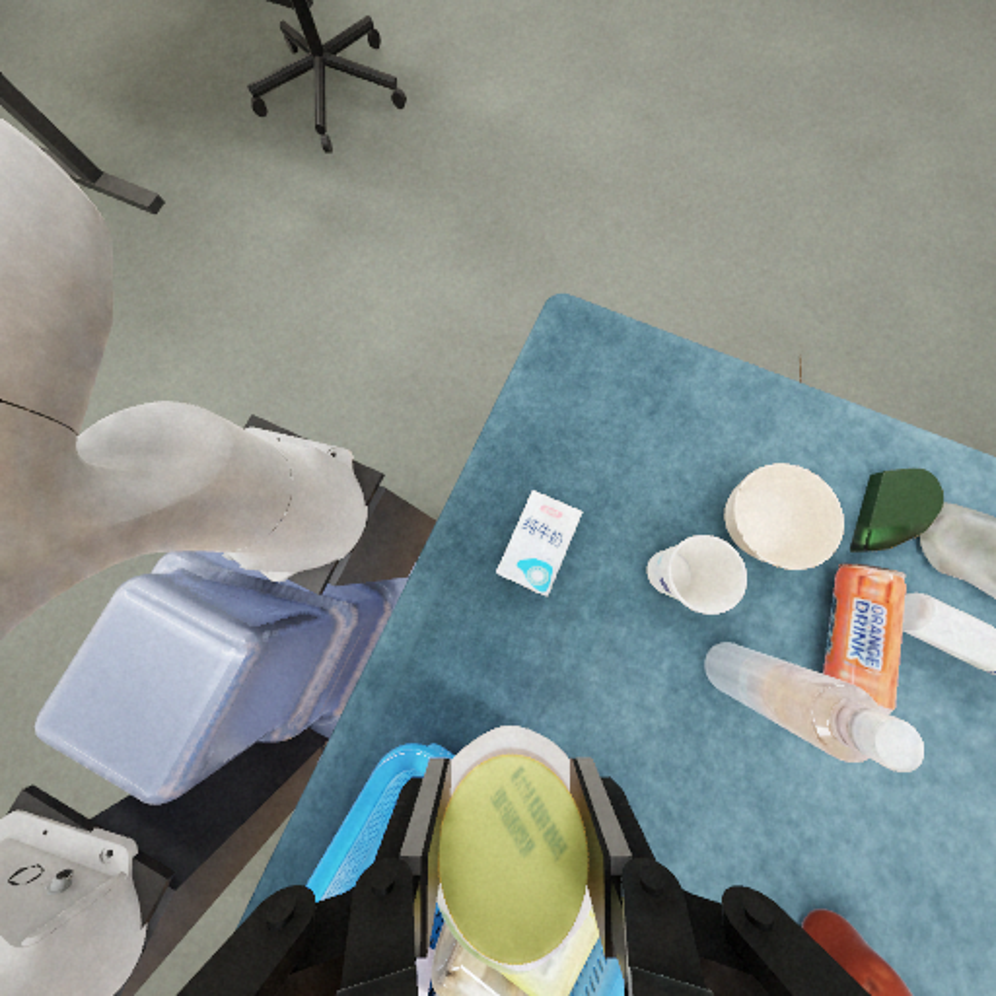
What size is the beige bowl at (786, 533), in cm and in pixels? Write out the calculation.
Actual size ≈ 12.4 cm
Edges: (734, 490), (839, 542)
Apparent size = √((839 − 734)² + (542 − 490)²) = 117 px
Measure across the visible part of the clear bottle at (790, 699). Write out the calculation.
Actual size ≈ 5.7 cm
Edges: (778, 725), (806, 669)
Apparent size = √((806 − 778)² + (725 − 669)²) = 63 px
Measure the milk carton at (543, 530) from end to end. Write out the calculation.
Actual size ≈ 10.7 cm
Edges: (521, 584), (557, 500)
Apparent size = √((557 − 521)² + (584 − 500)²) = 91 px
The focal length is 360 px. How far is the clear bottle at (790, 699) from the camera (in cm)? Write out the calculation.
Distance from the camera = focal length × actual size / apparent size = 360 × 5.7 / 63 = 32.6 cm
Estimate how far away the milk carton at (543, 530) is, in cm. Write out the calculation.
Distance from the camera = focal length × actual size / apparent size = 360 × 10.7 / 91 = 42.3 cm
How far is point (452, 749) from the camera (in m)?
0.414
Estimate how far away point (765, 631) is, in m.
0.430
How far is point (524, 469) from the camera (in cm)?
47.3
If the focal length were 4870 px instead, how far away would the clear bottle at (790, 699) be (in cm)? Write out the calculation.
Distance from the camera = focal length × actual size / apparent size = 4870 × 5.7 / 63 = 440.6 cm
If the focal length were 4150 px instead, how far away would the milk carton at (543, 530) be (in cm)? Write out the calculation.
Distance from the camera = focal length × actual size / apparent size = 4150 × 10.7 / 91 = 488.0 cm
